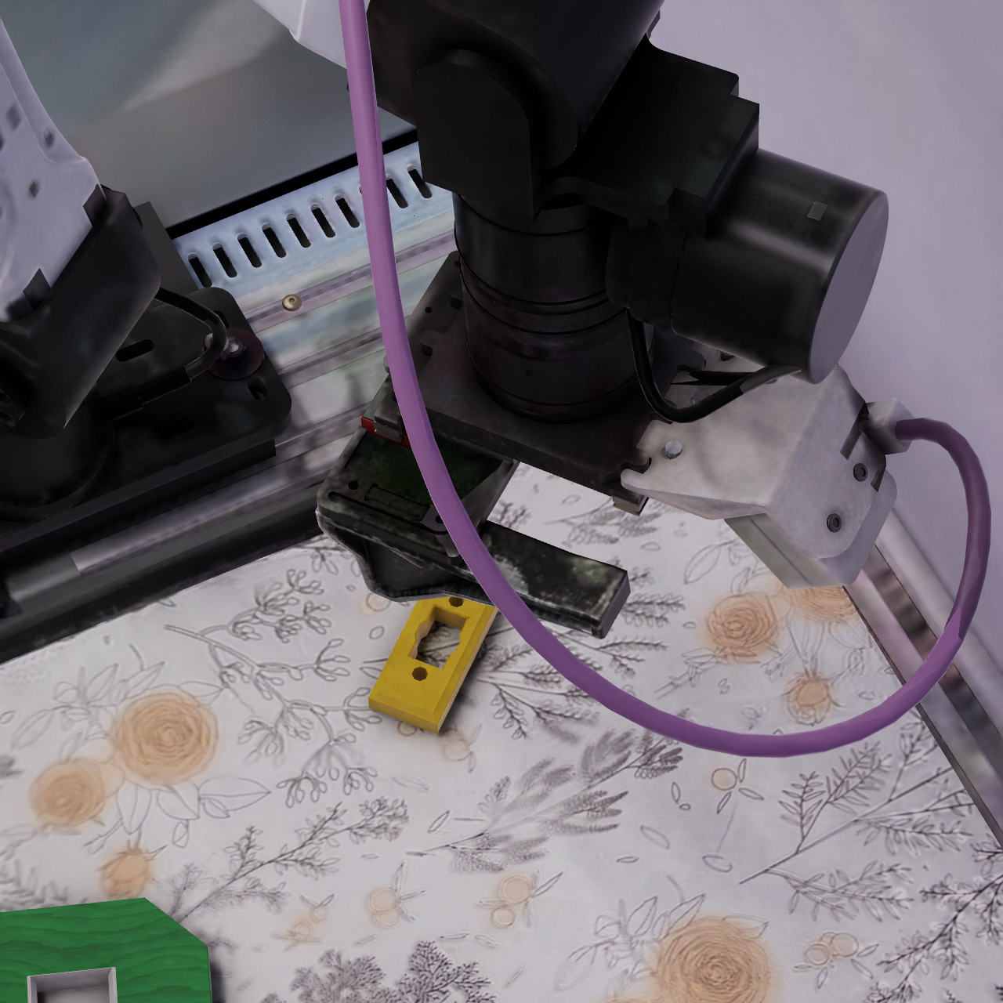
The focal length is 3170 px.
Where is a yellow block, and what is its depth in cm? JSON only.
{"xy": [410, 691], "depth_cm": 117.3}
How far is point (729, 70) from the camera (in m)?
1.263
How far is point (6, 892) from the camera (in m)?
1.144
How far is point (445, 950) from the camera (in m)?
1.134
